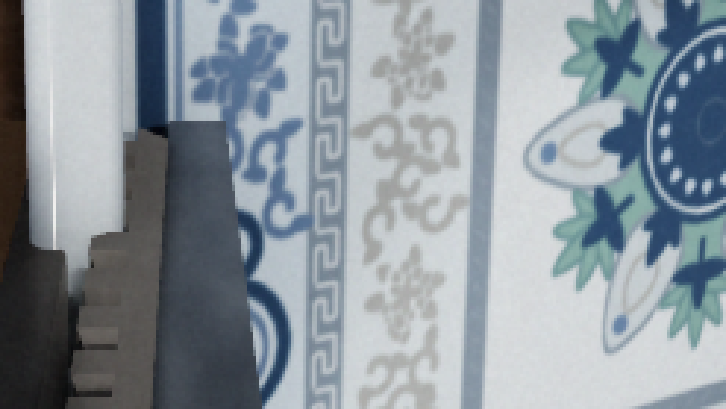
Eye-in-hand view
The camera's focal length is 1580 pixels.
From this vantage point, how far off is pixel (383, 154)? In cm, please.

12.1 cm

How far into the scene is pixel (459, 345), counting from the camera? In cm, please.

13.1 cm

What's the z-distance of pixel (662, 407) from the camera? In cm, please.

14.9 cm

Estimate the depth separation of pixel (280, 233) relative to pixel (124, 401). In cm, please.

4.6 cm

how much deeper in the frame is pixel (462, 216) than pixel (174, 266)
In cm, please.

4.6 cm

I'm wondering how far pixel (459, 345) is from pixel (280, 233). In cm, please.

2.2 cm

